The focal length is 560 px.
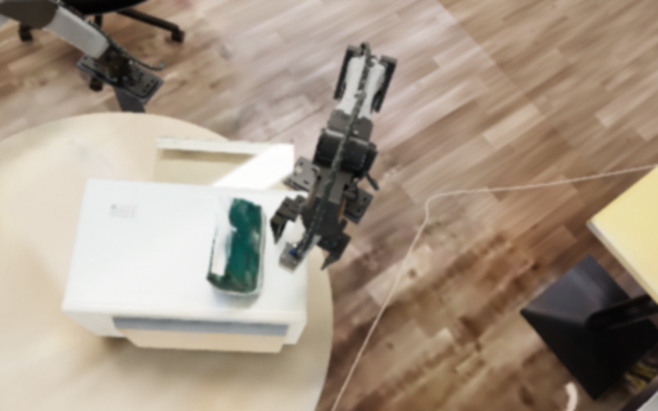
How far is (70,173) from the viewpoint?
4.356 ft

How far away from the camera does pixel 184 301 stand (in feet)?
3.201

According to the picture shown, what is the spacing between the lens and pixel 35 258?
1.241 metres

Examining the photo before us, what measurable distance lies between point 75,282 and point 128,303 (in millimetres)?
101

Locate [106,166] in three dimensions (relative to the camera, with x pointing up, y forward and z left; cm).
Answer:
(9.4, 134.7, 54.0)

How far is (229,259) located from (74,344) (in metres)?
0.513

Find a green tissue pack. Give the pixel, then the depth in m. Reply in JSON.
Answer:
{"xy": [241, 231], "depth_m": 0.967}

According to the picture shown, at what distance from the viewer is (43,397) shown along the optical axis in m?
1.135

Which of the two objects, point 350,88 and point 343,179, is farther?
point 350,88

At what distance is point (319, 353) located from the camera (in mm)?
1247

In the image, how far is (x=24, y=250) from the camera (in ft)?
4.082

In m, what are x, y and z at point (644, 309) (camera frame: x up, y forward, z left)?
(-0.336, 1.843, -1.008)

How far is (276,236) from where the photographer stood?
98.7 cm

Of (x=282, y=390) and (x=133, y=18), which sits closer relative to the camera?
(x=282, y=390)

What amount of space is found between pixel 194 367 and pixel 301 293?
1.191 feet

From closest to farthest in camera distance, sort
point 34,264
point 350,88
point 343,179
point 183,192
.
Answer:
1. point 343,179
2. point 350,88
3. point 183,192
4. point 34,264

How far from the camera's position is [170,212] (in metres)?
1.036

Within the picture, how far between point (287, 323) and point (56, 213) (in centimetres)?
65.7
